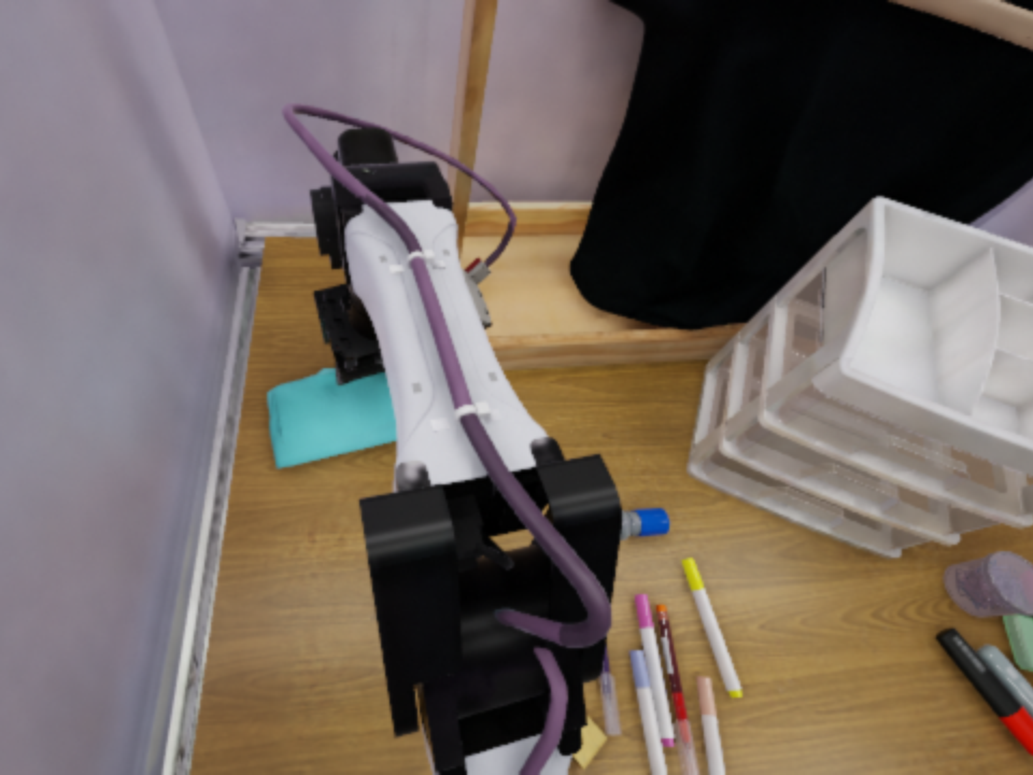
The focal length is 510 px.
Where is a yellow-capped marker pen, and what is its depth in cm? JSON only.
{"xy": [728, 679], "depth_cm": 47.3}
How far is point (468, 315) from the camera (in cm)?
24.0
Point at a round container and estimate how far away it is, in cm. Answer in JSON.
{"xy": [973, 586], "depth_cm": 51.9}
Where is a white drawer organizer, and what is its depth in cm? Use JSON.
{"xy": [937, 336], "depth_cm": 44.1}
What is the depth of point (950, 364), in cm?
41.5
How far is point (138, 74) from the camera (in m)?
0.456
